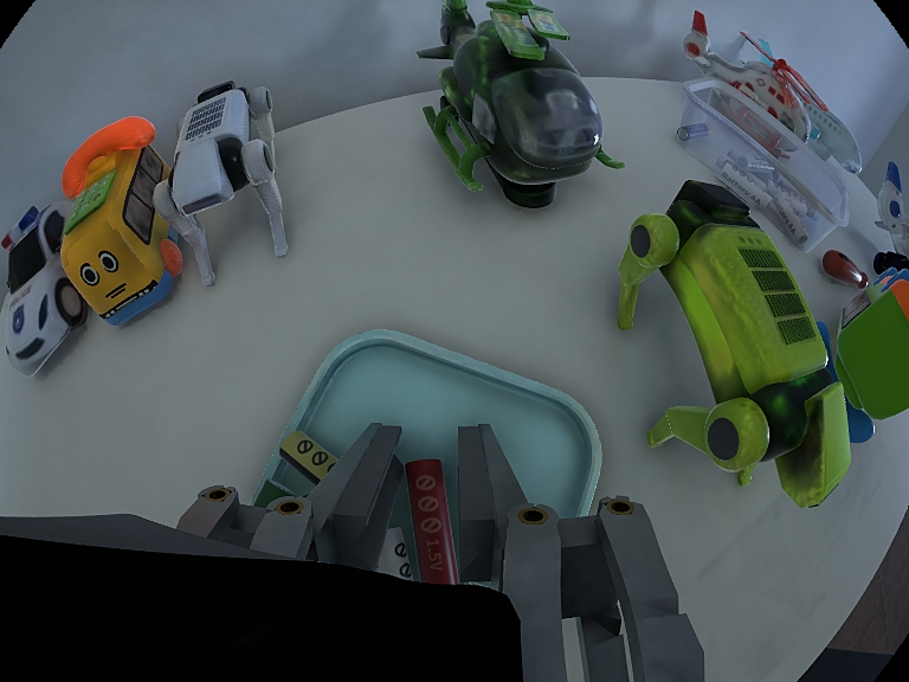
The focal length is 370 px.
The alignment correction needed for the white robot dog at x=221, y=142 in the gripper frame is 11 cm left and 14 cm up.
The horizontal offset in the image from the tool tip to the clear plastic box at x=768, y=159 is 25 cm right.
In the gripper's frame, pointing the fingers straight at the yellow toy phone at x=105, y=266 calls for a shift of 18 cm left and 8 cm up.
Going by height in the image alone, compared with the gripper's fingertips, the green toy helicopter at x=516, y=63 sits higher.
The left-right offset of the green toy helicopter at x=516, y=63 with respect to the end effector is 4 cm right.
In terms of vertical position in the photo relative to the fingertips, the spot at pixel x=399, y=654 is further down.
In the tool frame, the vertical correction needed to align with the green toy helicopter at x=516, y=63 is 17 cm up.
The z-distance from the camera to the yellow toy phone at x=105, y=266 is 14 cm.
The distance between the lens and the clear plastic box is 19 cm.
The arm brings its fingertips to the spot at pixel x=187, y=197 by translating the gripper 11 cm left, 11 cm up and 1 cm forward.
